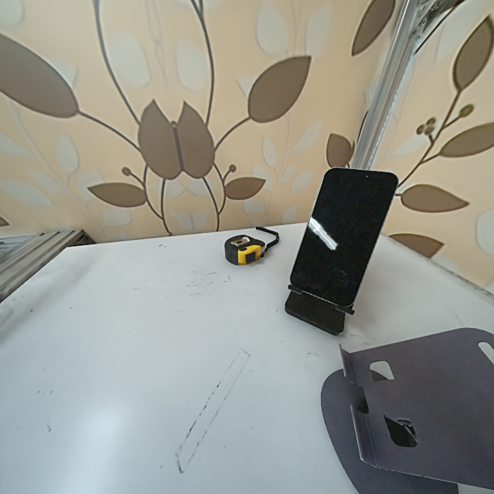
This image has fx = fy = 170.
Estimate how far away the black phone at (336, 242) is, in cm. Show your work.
Actual span ~ 14.5 cm
Edges: (317, 297), (364, 169)
Span in pixels = sqrt((364 - 317)**2 + (297 - 169)**2) = 136 px
Distance = focal length * actual span / span in pixels = 170 * 14.5 / 136 = 18.1 cm
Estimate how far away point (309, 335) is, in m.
0.195
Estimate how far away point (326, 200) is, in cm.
18.8
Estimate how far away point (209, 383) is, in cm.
15.7
